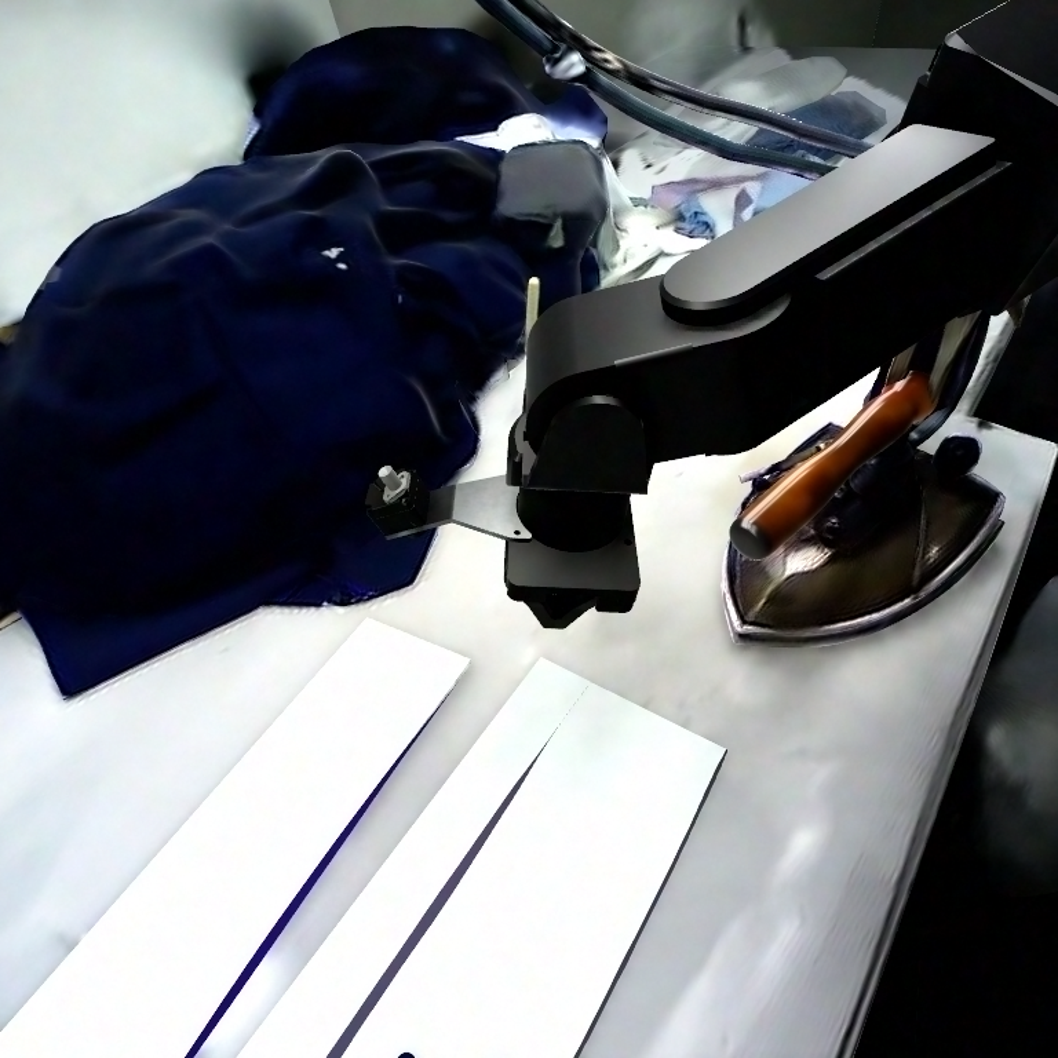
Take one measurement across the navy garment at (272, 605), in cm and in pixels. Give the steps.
Actual size ≈ 29.9 cm
Opposite edges: (44, 654), (418, 574)
Size in pixels = √((418 - 44)² + (654 - 574)²) = 382 px
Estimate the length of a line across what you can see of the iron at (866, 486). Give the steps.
Actual size ≈ 15.8 cm
Opposite edges: (821, 427), (946, 591)
Size in pixels = √((946 - 821)² + (591 - 427)²) = 206 px
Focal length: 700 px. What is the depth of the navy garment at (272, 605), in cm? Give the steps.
Distance = focal length · actual size / size in pixels = 700 · 29.9 / 382 = 54.8 cm
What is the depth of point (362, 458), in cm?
57.9
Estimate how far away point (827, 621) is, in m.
0.466
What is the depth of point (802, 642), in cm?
47.5
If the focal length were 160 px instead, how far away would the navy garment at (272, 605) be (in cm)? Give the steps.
Distance = focal length · actual size / size in pixels = 160 · 29.9 / 382 = 12.5 cm
